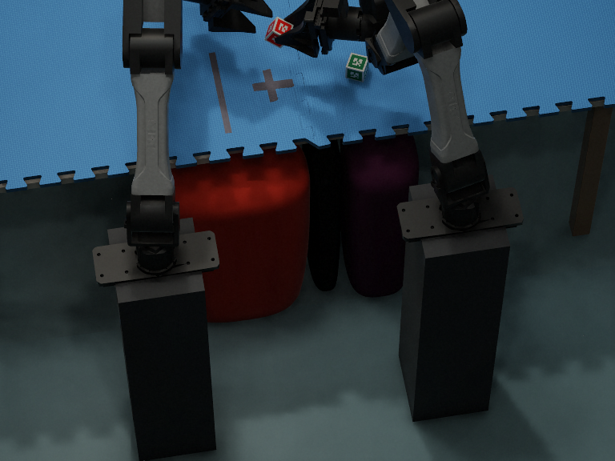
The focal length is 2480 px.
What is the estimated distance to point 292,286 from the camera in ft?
14.930

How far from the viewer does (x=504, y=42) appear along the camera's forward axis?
170.73 inches

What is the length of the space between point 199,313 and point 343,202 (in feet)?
1.675

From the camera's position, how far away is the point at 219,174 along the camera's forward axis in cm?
427.9

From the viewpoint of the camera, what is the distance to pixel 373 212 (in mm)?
4361

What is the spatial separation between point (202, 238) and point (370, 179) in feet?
1.318

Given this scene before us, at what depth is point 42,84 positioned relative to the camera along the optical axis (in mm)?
4291

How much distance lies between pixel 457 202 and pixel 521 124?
91.2cm

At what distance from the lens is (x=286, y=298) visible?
15.014 feet

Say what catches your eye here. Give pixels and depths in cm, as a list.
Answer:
- green cube (359,72): 427.1 cm
- red cube (278,26): 418.8 cm

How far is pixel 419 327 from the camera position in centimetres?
422.2

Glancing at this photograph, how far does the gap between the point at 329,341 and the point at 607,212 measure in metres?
0.604

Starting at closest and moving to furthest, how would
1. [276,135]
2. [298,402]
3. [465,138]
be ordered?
[465,138] < [276,135] < [298,402]

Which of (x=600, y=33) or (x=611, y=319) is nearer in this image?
(x=600, y=33)

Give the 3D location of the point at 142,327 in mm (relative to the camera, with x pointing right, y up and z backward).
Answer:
(-268, -159, -4052)

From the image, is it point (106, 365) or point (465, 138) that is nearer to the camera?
point (465, 138)

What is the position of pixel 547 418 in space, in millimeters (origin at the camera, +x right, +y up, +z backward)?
(436, -343, -4520)

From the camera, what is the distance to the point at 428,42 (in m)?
3.806
